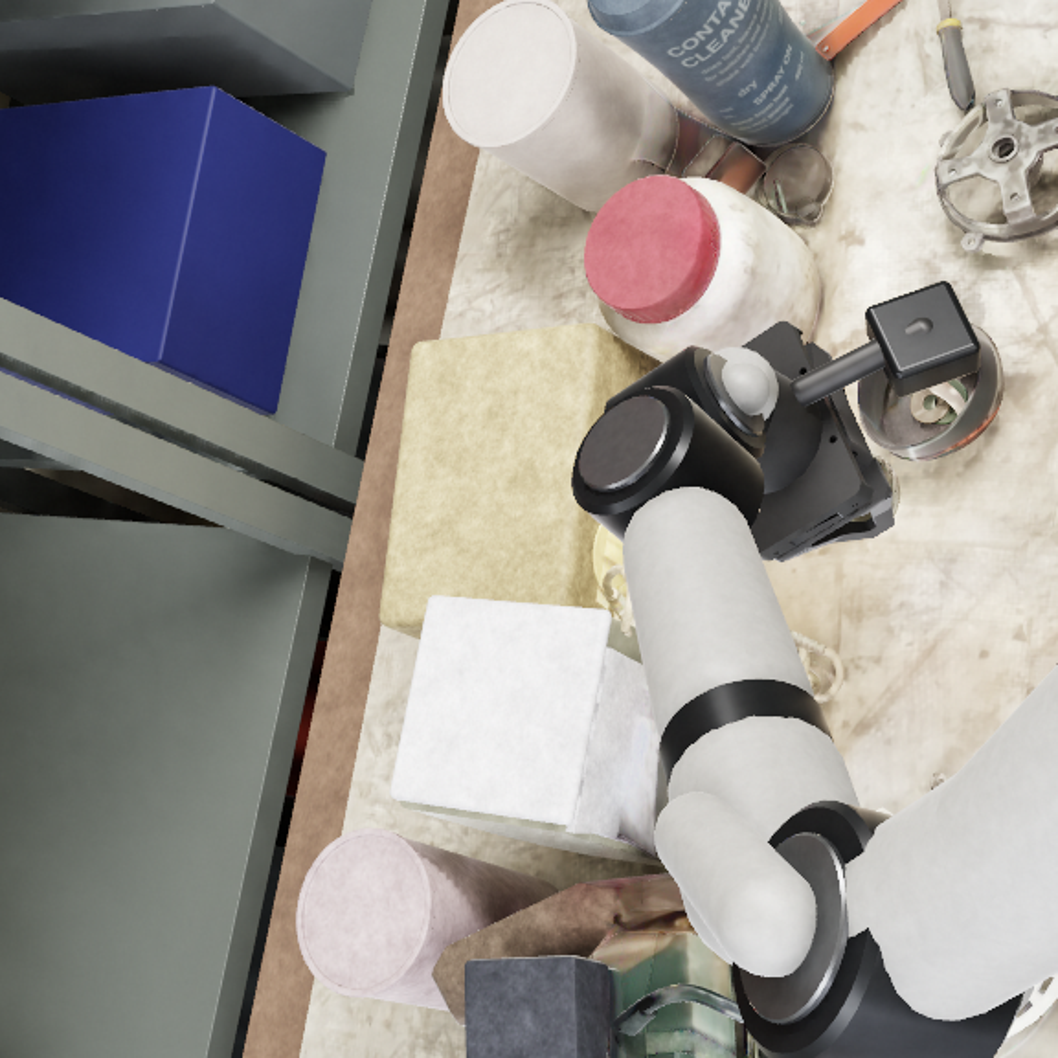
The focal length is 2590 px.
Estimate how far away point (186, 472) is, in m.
1.59
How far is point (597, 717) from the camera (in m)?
1.30
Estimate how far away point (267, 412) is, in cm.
175.3
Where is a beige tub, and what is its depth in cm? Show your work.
Pixel: (566, 111)
Edges: (512, 167), (608, 47)
Span in pixels = √((608 − 512)² + (167 − 47)²) = 154 px
True span ≈ 8.9 cm
Depth = focal length × true span / span in pixels = 2590 × 8.9 / 154 = 149.7 cm
